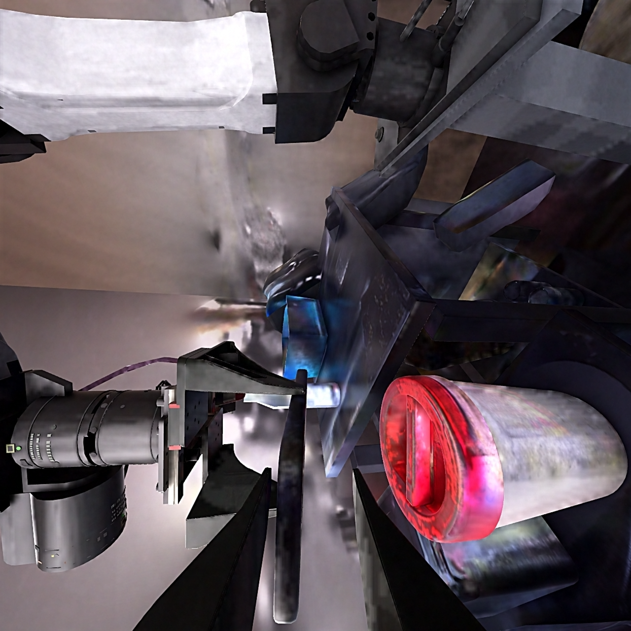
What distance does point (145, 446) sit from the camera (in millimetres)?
191

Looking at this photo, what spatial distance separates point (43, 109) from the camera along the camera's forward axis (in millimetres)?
177

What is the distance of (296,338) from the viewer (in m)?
0.717

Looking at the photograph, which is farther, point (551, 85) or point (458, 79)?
point (551, 85)

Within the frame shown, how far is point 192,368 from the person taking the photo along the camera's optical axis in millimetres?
172

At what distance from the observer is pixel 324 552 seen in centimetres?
66.9

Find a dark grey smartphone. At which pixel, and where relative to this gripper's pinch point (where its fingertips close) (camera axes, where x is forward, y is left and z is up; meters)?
(294,444), offset (-0.017, 0.008, 0.033)

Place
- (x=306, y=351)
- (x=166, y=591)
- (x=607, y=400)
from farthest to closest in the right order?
(x=306, y=351) > (x=607, y=400) > (x=166, y=591)

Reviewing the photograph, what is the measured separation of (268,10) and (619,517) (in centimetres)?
60.0

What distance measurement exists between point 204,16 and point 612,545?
1.637 metres

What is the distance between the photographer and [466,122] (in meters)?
0.262

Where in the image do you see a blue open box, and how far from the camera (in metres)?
(303, 342), 0.731 metres

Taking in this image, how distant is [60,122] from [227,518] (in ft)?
1.017

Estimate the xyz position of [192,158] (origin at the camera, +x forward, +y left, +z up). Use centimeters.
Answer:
(114.7, 54.7, 69.6)

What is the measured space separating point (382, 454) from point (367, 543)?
31.1 centimetres

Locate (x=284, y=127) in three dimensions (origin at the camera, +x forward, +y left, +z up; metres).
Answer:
(0.228, 0.027, 0.166)

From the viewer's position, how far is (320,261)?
92.9cm

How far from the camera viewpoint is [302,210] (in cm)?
133.6

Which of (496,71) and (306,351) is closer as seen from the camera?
(496,71)
